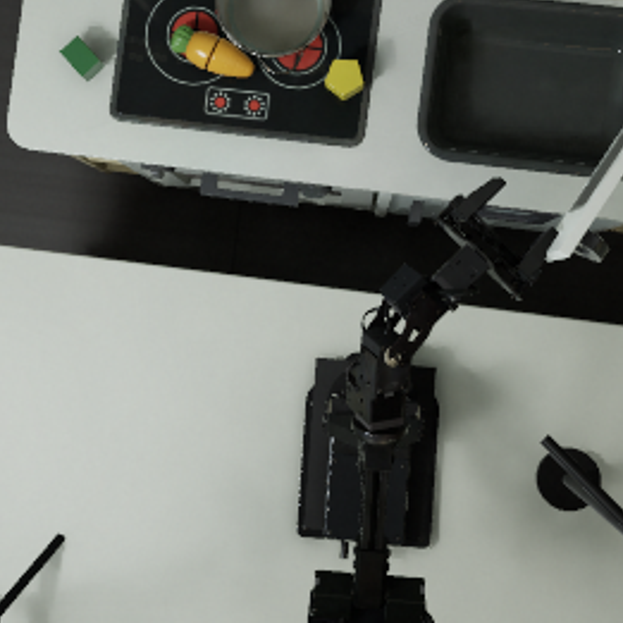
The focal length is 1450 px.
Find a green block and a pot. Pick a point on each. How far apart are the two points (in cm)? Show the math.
Green block: pixel (82, 60), depth ≈ 155.1 cm
Pot: pixel (247, 17), depth ≈ 156.6 cm
Difference across the image ≈ 18.3 cm
Depth difference = 156.6 - 155.1 = 1.5 cm
Distance = sqrt(difference across the image^2 + depth difference^2) = sqrt(18.3^2 + 1.5^2) = 18.4 cm
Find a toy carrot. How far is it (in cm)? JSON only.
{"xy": [237, 63], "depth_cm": 153.6}
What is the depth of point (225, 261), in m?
2.118
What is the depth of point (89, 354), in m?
1.695
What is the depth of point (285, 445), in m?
1.663
